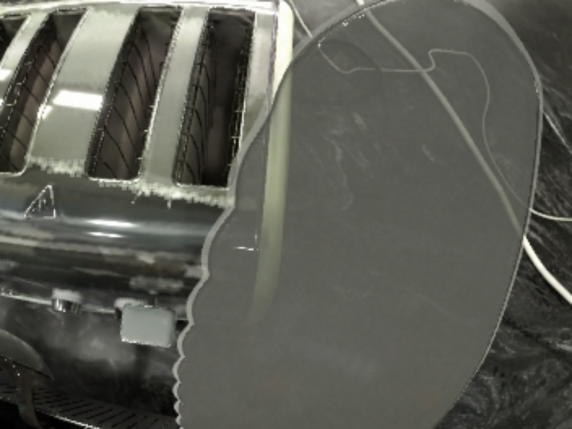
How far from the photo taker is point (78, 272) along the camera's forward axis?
195 millimetres

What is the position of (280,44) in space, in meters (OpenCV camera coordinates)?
(-0.003, -0.109, 0.233)

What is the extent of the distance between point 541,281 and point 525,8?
1.804 ft

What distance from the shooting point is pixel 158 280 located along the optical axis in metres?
0.20

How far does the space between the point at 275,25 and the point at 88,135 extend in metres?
0.14

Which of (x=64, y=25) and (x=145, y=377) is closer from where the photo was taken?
(x=64, y=25)

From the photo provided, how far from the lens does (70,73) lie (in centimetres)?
20.5

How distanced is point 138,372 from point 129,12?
0.982 ft

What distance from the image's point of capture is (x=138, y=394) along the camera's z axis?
30.6cm

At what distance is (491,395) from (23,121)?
0.50m

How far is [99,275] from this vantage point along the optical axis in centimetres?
19.7

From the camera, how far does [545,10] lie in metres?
0.61

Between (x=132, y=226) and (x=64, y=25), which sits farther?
(x=64, y=25)

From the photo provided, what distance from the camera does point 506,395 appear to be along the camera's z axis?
1.151 ft

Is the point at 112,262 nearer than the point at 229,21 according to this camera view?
Yes

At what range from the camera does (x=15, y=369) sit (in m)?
0.18

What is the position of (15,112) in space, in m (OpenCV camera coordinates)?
(-0.181, -0.071, 0.211)
